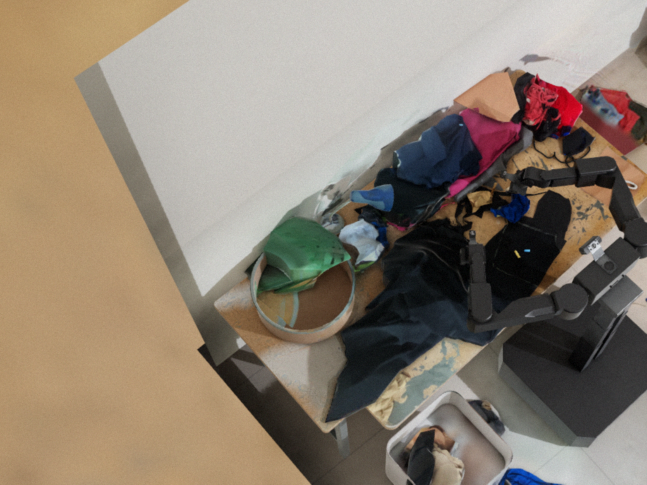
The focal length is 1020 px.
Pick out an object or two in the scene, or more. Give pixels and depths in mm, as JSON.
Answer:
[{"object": "black fabric offcut", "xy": [497, 200], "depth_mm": 4579}, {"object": "round brown container", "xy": [334, 295], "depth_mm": 4431}, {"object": "navy blue fabric", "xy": [443, 143], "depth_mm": 4485}, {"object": "dark cloth", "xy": [582, 139], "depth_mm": 4670}, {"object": "large black fabric", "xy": [412, 310], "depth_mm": 4287}, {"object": "green cloth", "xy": [290, 253], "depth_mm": 4310}]

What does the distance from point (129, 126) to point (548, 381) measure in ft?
8.451

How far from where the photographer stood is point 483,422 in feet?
14.720

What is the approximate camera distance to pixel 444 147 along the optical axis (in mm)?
4479

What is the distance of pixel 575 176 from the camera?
14.016ft

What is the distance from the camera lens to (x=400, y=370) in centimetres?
428.1

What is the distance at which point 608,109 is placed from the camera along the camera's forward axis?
5.561 meters

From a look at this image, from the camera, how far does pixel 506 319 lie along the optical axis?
3.947 meters

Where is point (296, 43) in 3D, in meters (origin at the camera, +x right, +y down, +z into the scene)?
(-0.089, -0.661, 3.370)

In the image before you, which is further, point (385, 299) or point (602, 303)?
point (385, 299)

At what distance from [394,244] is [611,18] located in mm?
1836

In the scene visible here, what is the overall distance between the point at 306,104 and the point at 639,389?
86.58 inches

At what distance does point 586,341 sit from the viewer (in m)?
4.494

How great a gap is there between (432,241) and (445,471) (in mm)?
1001

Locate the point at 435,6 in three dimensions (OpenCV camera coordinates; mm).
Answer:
(424, -892, 3840)

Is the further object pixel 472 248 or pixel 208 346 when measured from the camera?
pixel 208 346

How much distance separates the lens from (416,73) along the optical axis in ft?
13.671
